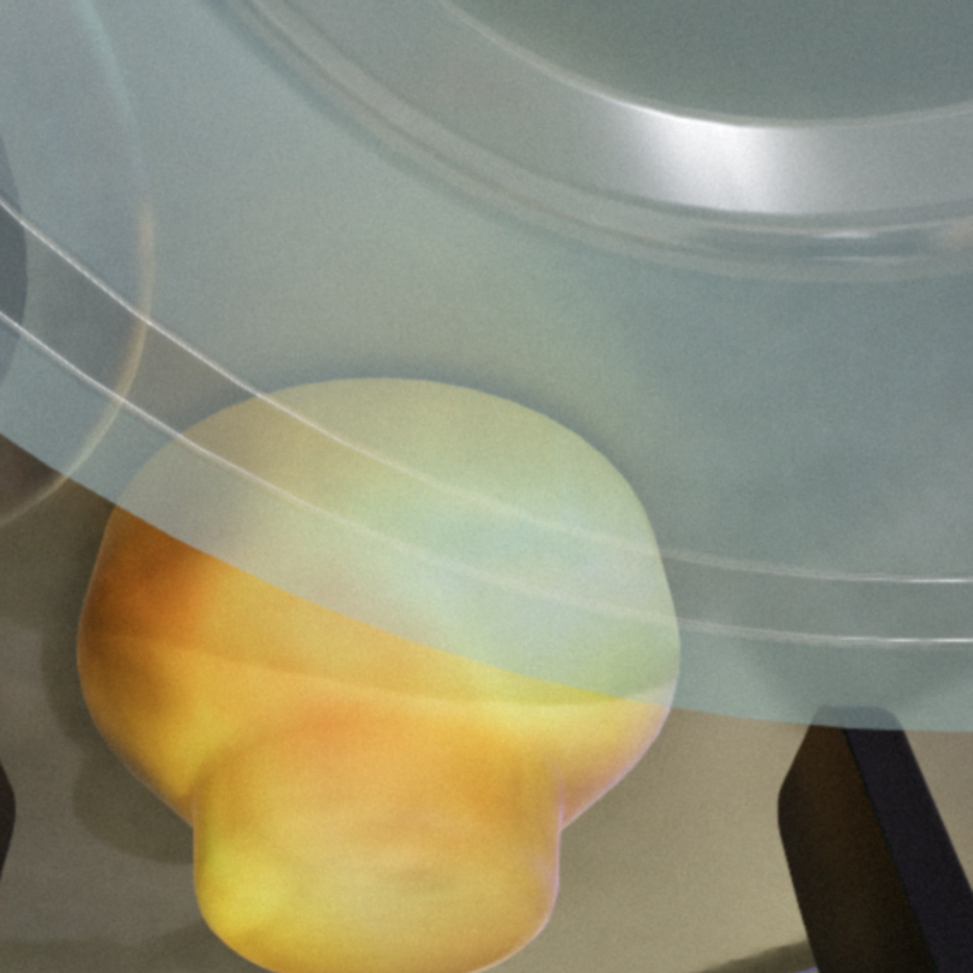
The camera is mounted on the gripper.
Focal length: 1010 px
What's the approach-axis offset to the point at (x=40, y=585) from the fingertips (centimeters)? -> 1.2 centimeters
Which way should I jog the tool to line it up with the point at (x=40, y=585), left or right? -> Left
